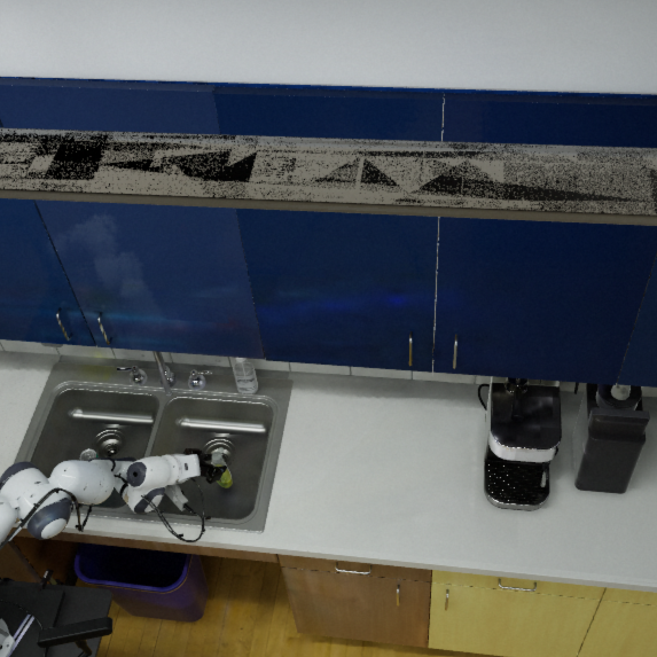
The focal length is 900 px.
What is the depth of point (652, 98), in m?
1.599
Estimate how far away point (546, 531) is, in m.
2.581
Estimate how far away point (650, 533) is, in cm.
255.5
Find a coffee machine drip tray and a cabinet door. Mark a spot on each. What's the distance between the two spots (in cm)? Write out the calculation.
Coffee machine drip tray: at (514, 490), depth ≈ 262.6 cm
Cabinet door: at (490, 620), depth ≈ 287.7 cm
Gap across the image ≈ 46.4 cm
Depth gap = 287.7 - 262.6 = 25.1 cm
Straight-line distance = √(gap across the image² + depth gap²) = √(46.4² + 25.1²) = 52.8 cm
